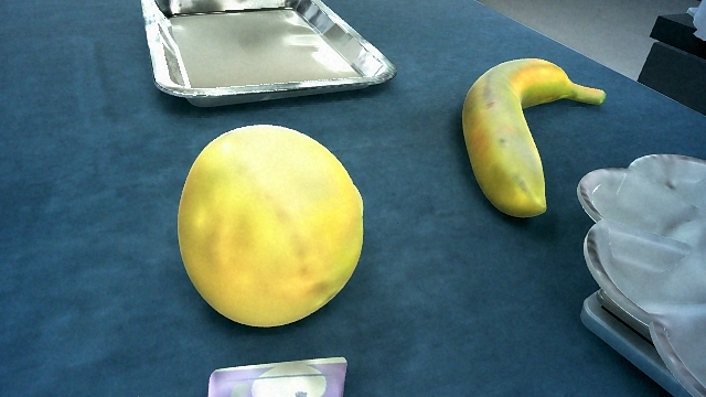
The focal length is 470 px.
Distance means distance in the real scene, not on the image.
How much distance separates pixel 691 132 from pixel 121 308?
381 mm

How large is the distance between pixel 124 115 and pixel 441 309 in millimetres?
249

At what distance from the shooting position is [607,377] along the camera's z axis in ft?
0.580

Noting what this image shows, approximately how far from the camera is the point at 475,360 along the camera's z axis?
0.180 meters

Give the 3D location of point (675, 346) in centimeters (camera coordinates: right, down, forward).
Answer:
(10.2, 4.7, 14.8)

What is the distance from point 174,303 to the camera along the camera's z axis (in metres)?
0.194

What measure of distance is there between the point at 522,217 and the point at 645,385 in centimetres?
9.8

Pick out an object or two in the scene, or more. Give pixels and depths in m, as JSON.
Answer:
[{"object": "yellow pear", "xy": [287, 236], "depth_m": 0.149}, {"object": "yellow banana", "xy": [516, 172], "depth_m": 0.236}]

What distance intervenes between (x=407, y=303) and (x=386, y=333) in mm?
18

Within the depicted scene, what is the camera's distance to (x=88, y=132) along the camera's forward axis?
0.298m

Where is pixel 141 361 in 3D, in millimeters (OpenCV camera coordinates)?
(-78, 60, 172)

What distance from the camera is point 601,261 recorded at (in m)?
0.172

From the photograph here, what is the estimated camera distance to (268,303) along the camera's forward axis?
0.525ft

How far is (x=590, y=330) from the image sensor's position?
0.630 feet

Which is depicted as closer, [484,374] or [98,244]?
[484,374]

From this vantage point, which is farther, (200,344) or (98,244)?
(98,244)

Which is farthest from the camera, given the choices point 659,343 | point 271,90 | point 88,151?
point 271,90

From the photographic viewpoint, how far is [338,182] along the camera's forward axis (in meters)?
0.163
